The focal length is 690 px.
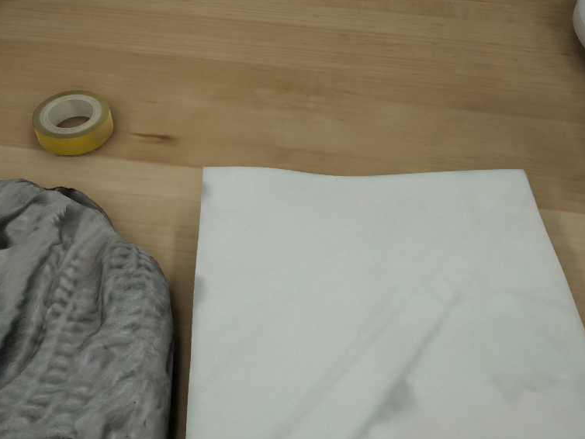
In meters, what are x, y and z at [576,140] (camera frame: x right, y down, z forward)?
(0.173, -0.048, 0.420)

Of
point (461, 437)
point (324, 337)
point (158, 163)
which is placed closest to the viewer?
point (461, 437)

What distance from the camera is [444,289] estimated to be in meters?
0.302

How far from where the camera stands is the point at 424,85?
0.454 m

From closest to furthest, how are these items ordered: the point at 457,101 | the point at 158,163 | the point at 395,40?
the point at 158,163 → the point at 457,101 → the point at 395,40

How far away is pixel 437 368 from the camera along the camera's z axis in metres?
0.274

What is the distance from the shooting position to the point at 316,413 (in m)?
0.262

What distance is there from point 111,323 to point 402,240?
136 mm

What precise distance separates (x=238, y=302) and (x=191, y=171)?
5.19 inches

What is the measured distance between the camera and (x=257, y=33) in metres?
0.493

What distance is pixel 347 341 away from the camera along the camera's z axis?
0.923 ft

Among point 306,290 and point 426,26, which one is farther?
point 426,26

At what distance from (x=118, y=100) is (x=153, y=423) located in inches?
9.37

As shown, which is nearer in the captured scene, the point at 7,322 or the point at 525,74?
the point at 7,322

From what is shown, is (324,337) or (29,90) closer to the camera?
(324,337)

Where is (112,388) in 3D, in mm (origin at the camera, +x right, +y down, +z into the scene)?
(-73, 69, 282)

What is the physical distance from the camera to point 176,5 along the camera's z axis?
51.7cm

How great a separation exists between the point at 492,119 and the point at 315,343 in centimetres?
22.2

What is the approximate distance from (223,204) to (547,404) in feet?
0.540

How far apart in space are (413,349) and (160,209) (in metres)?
0.169

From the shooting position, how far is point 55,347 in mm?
295

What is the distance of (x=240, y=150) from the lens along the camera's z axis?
1.353 feet

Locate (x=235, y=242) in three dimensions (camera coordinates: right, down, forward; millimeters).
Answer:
(-26, 10, 313)
